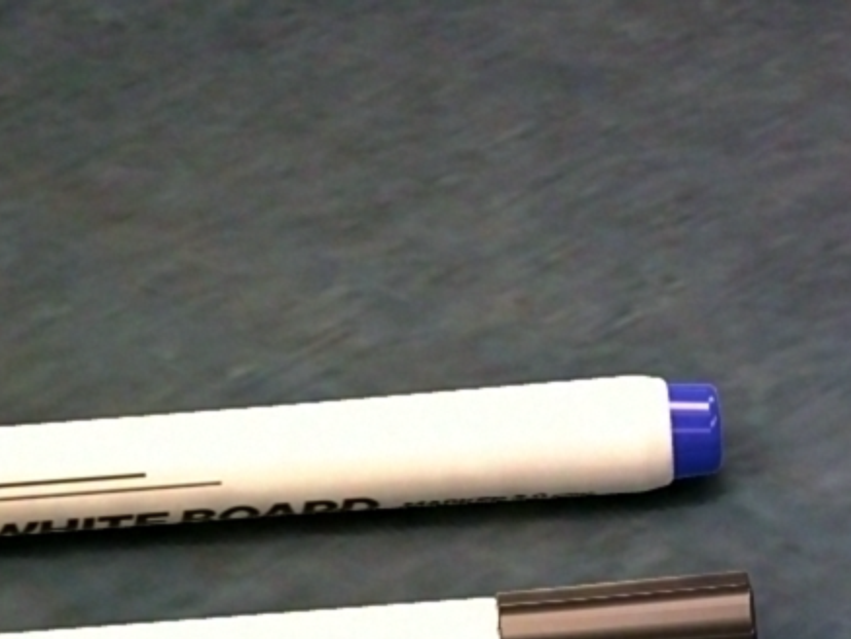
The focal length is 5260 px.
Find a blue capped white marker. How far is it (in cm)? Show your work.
Pixel: (661, 441)
Opposite edges: (282, 407), (290, 514)
Size in pixels = √((290 - 282)² + (514 - 407)²) = 107 px
Real size ≈ 1.4 cm
Depth = focal length × real size / size in pixels = 5260 × 1.4 / 107 = 68.8 cm
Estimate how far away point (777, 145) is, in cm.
79.2
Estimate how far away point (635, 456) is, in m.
0.703
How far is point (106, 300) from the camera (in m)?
0.771
